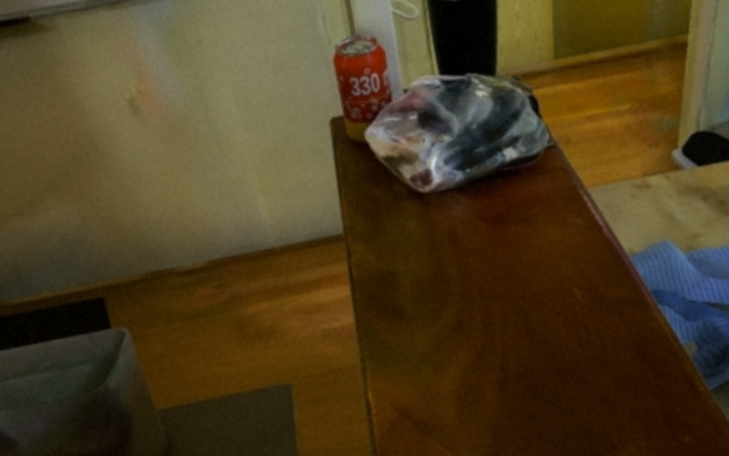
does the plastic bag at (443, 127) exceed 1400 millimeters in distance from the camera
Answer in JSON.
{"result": false}
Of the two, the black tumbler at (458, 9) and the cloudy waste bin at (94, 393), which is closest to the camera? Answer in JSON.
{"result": "black tumbler"}
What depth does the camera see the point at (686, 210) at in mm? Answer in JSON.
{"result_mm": 961}
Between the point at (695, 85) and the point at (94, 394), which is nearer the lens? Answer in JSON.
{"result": "point at (94, 394)"}
